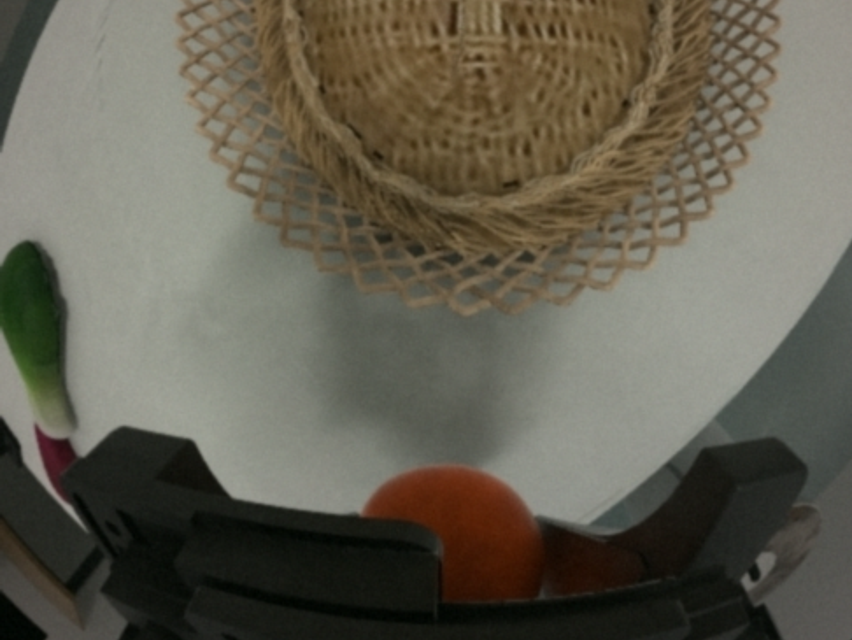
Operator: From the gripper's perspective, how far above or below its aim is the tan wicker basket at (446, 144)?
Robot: 147 mm up.
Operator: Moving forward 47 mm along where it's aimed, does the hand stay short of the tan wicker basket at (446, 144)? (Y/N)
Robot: Y.
